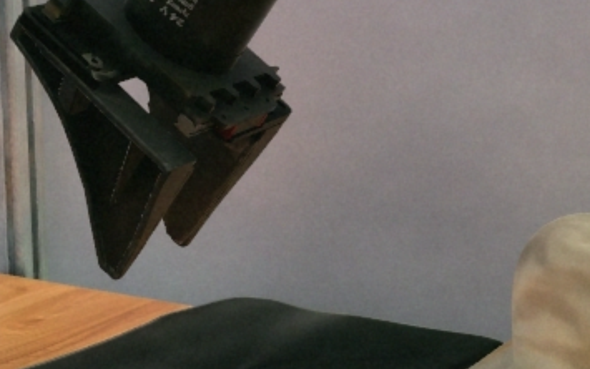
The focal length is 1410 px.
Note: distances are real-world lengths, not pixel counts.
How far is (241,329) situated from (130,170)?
0.311 metres

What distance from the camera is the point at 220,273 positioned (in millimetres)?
1068

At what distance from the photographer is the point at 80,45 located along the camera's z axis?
0.610m

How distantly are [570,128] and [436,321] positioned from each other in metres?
0.168

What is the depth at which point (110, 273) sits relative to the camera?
643 millimetres

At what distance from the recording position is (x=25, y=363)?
86.7 centimetres

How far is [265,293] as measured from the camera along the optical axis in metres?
1.049

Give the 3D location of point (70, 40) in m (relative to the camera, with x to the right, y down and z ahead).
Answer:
(-0.098, -0.063, 0.609)

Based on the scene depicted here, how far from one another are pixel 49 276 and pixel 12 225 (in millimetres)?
55

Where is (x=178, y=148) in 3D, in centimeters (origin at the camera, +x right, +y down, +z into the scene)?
(-5.0, -1.5, 60.4)

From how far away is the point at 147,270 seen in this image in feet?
3.624

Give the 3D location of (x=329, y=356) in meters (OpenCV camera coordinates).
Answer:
(0.021, 0.103, 0.852)

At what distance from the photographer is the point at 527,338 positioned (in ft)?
2.391

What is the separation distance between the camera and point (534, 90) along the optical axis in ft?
3.001

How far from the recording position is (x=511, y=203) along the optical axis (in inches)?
36.84

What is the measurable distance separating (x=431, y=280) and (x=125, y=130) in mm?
424

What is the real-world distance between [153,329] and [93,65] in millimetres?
343
